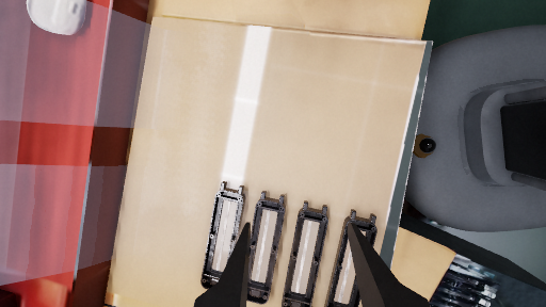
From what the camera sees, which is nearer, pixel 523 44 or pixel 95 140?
pixel 95 140

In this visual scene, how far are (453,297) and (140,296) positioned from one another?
729 mm

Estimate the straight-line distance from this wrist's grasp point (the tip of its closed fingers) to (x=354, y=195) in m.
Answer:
0.182

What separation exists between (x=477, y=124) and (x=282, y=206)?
2.023 feet

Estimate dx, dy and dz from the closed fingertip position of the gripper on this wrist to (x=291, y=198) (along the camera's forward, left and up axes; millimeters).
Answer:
(174, -9, -21)

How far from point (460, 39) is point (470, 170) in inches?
13.86

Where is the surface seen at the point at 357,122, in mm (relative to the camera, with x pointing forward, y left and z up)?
(263, -86, 32)

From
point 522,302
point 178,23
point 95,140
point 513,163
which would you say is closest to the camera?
point 95,140

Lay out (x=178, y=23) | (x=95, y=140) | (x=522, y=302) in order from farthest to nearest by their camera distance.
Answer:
(x=522, y=302) > (x=178, y=23) > (x=95, y=140)

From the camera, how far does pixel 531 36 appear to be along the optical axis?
659mm

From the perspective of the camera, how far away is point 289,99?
10.65 inches

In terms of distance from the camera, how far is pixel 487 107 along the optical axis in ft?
2.003

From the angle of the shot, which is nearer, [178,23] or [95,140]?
[95,140]

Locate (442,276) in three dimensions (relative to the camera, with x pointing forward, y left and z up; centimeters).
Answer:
(65.1, -42.2, -30.7)

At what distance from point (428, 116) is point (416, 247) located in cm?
34.3

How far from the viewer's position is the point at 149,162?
29.8cm

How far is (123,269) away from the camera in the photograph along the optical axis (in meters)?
0.315

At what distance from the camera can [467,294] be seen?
2.136 feet

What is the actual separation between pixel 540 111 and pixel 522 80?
0.239 m

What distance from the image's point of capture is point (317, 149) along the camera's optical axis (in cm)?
27.1

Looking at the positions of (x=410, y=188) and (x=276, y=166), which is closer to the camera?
(x=276, y=166)

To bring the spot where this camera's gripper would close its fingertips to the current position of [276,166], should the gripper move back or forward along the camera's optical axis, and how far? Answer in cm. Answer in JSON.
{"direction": "forward", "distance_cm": 17.4}

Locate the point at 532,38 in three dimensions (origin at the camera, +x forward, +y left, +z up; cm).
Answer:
(65.8, -65.5, 28.9)

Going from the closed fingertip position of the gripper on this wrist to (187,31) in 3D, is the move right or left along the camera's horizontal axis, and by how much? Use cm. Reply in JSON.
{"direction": "left", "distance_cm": 10.2}

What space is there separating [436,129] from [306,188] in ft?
1.945

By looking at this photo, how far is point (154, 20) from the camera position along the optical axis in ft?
0.928

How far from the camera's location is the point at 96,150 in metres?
0.258
